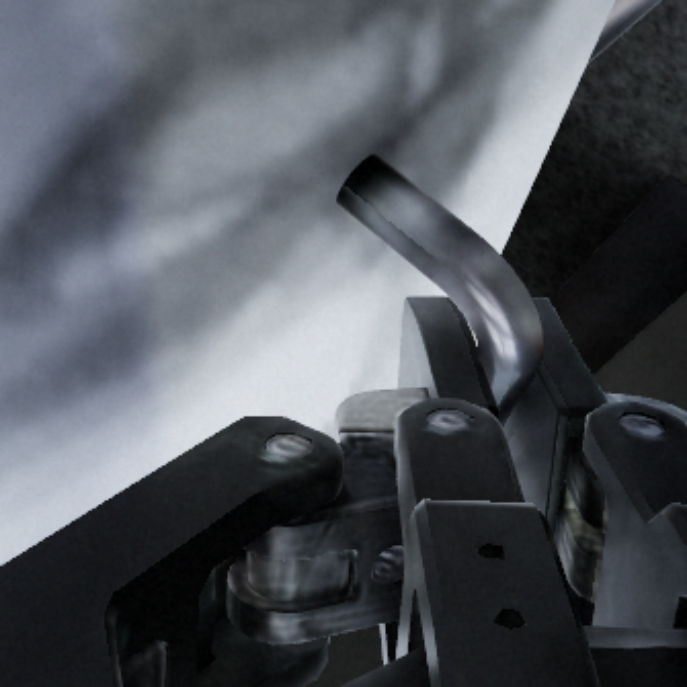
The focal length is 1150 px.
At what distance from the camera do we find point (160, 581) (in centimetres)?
10.1

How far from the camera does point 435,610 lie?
0.091 metres

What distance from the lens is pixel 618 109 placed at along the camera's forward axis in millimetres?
1021

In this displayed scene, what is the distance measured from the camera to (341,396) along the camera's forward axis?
22.9 centimetres

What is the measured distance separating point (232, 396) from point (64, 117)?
8.9cm

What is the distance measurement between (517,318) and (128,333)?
0.048m

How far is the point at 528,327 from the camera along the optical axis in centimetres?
13.9

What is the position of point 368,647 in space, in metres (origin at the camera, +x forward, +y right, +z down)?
(0.630, 0.013, 0.162)

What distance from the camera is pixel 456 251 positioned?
0.448 feet

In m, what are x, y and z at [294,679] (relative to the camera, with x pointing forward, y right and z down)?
(0.125, -0.005, 0.036)

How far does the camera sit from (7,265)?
0.089 m

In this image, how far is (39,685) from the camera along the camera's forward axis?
0.282ft

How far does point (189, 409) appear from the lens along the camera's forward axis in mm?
154

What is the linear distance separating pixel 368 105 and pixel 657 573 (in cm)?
5.8

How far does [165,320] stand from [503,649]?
0.055 meters

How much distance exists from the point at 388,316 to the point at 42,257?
0.125 metres

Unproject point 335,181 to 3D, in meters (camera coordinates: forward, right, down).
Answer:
(0.138, -0.001, -0.020)
